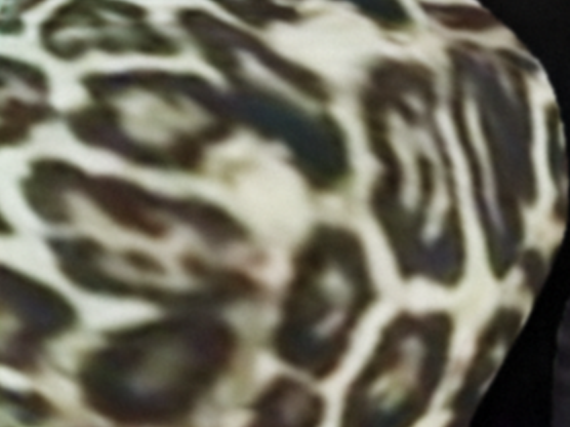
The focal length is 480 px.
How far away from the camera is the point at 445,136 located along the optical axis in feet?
0.31

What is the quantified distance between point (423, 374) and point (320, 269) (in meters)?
0.03

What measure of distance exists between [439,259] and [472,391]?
30mm

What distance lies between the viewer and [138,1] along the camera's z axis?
11.9 cm

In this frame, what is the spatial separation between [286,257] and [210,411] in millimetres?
31

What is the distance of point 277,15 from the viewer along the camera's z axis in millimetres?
108

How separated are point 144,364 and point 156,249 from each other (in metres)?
0.02

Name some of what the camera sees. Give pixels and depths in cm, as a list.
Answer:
- leopard print fabric (300, 368): 8.2 cm

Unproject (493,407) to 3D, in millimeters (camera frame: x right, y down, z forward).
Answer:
(55, 50, 111)

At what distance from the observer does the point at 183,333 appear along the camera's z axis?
0.08 meters

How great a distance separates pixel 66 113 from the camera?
100mm

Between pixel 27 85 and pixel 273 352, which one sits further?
pixel 27 85

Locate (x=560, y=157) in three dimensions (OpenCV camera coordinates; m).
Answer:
(0.063, -0.014, 0.097)

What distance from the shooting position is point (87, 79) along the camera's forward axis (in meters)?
0.10

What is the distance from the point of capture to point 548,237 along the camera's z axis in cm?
9.4

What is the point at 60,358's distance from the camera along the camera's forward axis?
8.4cm

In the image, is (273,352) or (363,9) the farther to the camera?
(363,9)
